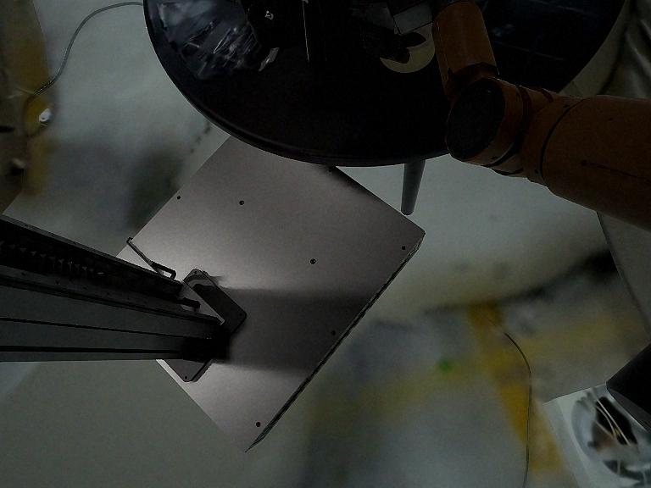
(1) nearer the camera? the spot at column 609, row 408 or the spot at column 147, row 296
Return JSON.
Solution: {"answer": "spot at column 147, row 296"}
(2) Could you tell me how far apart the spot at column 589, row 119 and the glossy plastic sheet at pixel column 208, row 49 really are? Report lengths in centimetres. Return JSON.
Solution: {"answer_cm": 64.5}
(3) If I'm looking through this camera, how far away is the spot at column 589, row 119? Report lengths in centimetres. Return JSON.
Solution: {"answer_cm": 28.8}
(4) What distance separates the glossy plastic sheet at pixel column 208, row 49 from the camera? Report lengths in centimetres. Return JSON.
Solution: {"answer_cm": 71.6}
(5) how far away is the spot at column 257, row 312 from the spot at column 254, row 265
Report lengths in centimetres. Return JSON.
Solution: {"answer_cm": 10.6}
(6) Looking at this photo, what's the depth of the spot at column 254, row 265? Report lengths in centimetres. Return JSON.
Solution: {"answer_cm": 89.9}
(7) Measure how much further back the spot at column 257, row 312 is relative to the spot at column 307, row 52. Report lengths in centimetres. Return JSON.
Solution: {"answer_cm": 19.6}
